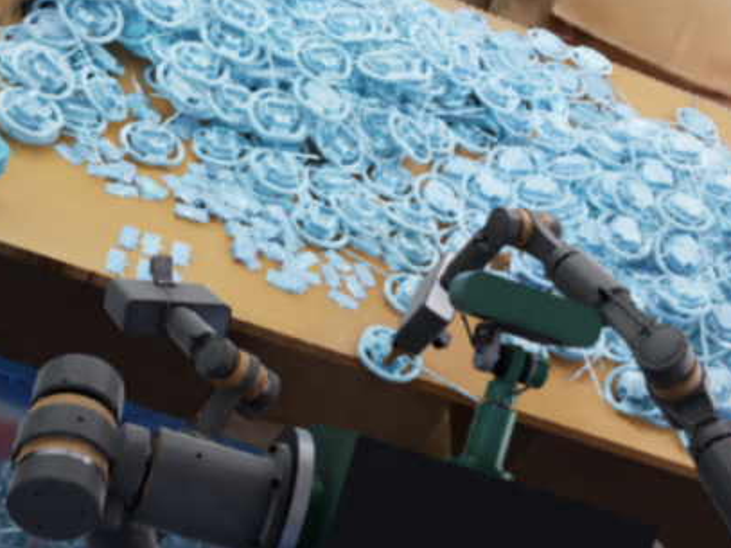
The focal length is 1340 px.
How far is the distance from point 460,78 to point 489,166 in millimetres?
169

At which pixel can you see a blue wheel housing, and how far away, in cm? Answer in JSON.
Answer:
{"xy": [277, 117], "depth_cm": 216.9}

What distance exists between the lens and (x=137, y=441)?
121.6 cm

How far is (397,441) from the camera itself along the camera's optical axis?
9.621ft

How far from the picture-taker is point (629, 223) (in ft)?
7.660

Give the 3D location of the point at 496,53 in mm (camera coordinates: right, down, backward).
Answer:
(253, -427, -2608)

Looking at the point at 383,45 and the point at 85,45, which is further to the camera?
the point at 383,45

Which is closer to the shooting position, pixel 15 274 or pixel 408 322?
pixel 408 322

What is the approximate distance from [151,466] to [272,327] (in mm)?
736

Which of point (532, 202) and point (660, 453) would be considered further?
point (532, 202)

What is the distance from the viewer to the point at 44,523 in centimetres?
118.1

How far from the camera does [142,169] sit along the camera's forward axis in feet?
6.811

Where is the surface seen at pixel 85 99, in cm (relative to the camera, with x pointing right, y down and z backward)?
(-43.9, -27.3, -209.3)

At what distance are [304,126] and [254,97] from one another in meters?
0.094

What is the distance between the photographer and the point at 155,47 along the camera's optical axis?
2206mm

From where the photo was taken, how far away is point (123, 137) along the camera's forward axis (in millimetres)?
2090

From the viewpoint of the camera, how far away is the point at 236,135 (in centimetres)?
221.4

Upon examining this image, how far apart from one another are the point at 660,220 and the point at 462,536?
1272 mm
